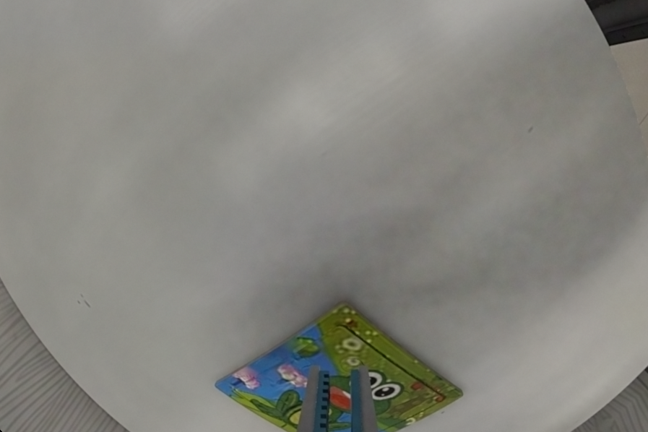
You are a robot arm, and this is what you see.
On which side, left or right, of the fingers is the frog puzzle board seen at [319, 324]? Left.
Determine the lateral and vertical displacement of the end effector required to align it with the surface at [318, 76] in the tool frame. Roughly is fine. Left 0.01 meters / up 0.13 meters.
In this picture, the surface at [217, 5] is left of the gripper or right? Left.
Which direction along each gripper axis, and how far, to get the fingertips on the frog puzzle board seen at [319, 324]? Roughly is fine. Left 0.01 meters / down 0.02 meters / forward 0.07 meters.
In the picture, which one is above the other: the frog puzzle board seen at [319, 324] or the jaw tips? The frog puzzle board seen at [319, 324].
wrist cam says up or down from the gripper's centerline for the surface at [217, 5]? Up.
